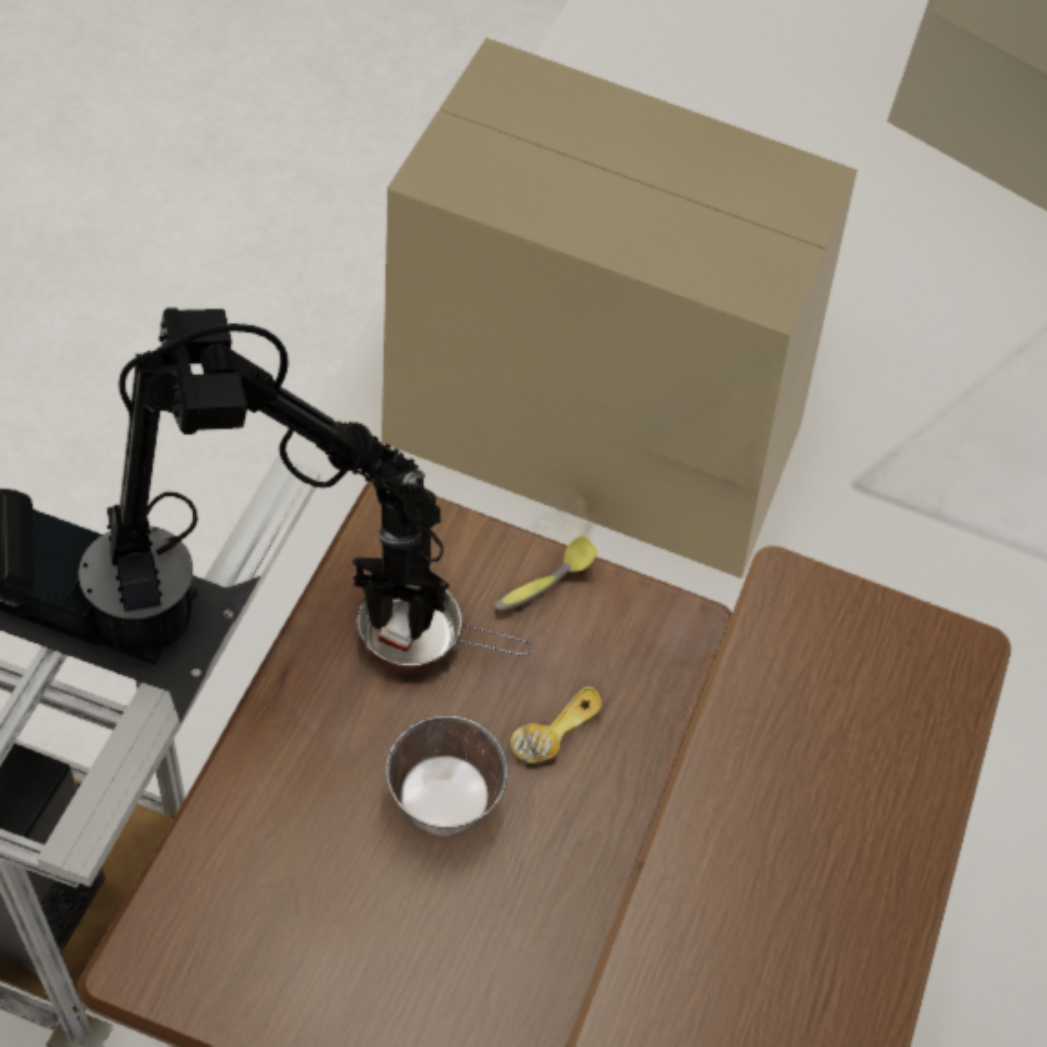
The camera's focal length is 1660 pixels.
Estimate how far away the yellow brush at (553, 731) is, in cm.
166.0
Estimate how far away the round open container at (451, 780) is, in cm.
157.7
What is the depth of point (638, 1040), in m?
1.328
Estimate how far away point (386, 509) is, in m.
1.546
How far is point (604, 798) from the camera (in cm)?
158.7
